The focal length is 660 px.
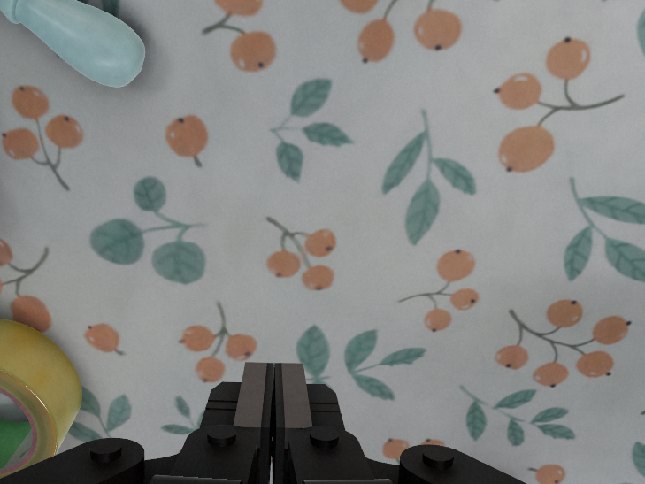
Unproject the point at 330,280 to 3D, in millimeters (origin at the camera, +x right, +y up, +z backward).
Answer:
(5, -23, -403)

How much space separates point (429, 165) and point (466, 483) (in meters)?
0.280

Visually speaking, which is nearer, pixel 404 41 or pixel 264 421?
pixel 264 421

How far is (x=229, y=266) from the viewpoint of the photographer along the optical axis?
1.316 ft

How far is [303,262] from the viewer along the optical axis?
1.306ft

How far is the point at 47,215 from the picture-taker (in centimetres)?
38.8

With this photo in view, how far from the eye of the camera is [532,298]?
1.332ft

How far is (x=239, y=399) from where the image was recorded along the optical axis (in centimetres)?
13.1

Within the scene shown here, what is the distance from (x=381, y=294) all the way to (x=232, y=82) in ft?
0.507

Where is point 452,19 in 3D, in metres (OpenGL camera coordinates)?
(0.065, 0.111, -0.334)

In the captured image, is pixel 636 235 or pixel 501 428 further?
pixel 501 428

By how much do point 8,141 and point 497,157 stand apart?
0.897 feet

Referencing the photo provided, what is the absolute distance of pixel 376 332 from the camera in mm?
420

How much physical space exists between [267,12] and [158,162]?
0.102m

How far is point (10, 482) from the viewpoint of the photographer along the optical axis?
0.095m

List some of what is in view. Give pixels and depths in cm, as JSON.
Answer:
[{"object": "yellow tape roll", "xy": [1, 451], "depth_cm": 43.6}, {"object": "light blue toy hammer", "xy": [89, 37], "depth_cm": 30.9}]

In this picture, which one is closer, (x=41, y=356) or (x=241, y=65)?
(x=241, y=65)

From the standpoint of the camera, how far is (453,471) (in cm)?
10.5
